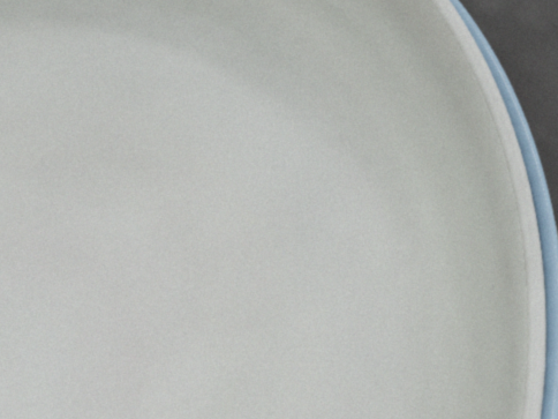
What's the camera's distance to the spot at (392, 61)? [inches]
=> roughly 9 inches
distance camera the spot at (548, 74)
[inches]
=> roughly 10 inches
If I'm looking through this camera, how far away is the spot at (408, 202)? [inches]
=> roughly 9 inches
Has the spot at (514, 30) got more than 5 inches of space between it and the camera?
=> yes
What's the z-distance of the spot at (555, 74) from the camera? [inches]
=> roughly 10 inches
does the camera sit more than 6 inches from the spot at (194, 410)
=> yes
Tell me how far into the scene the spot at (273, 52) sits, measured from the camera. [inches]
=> roughly 10 inches
